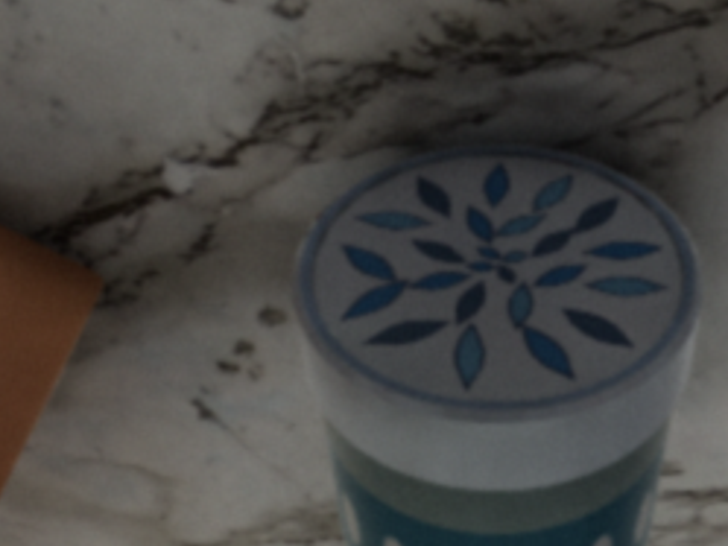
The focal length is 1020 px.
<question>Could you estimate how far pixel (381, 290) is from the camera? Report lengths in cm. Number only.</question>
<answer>15.6</answer>
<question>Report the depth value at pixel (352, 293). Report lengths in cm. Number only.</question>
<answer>15.6</answer>
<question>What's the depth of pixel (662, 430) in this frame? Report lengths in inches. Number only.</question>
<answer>6.3</answer>
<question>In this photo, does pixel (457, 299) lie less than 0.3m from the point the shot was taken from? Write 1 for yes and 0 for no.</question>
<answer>1</answer>
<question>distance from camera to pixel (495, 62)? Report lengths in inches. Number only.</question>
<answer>6.7</answer>
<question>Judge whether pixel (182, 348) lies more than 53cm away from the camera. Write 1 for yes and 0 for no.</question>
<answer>0</answer>
